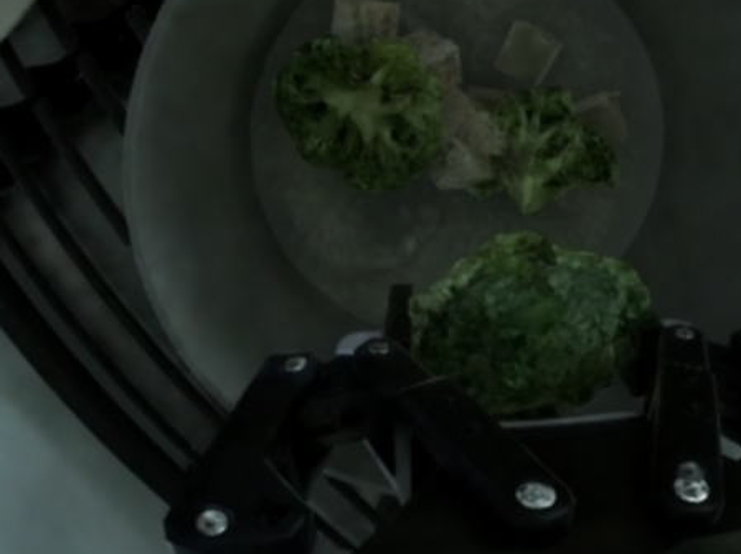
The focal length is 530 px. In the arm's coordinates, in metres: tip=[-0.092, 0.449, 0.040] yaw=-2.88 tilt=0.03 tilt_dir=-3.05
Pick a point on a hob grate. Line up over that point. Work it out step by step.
Hob grate: at (10, 302)
Spot straight below the gripper: (477, 239)
Offset right in the image ≈ -0.263 m
Offset up in the image ≈ -0.034 m
Image right, in the arm's axes = (cos(yaw), sin(yaw)) = (cos(-2.88), sin(-2.88)) = (-0.966, -0.259)
Image up, in the arm's axes = (-sin(yaw), cos(yaw)) = (0.259, -0.966)
Move = offset right × image right + offset up × image up = -0.263 × (-0.966, -0.259) + (-0.034) × (0.259, -0.966) = (0.245, 0.101) m
New position = tip + move = (-0.092, 0.449) + (0.245, 0.101) = (0.153, 0.550) m
Length of the move = √(0.245² + 0.101²) = 0.265 m
Lined up before the move (within 0.02 m)? 0.265 ≥ 0.02, so no
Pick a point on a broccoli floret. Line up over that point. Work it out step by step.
Broccoli floret: at (337, 106)
Spot straight below the gripper: (477, 239)
Offset right in the image ≈ -0.053 m
Offset up in the image ≈ 0.061 m
Image right, in the arm's axes = (cos(yaw), sin(yaw)) = (cos(-2.88), sin(-2.88)) = (-0.966, -0.259)
Image up, in the arm's axes = (-sin(yaw), cos(yaw)) = (0.259, -0.966)
Move = offset right × image right + offset up × image up = -0.053 × (-0.966, -0.259) + 0.061 × (0.259, -0.966) = (0.067, -0.045) m
New position = tip + move = (-0.092, 0.449) + (0.067, -0.045) = (-0.025, 0.404) m
Length of the move = √(0.067² + (-0.045)²) = 0.081 m
Lined up before the move (within 0.02 m)? 0.081 ≥ 0.02, so no
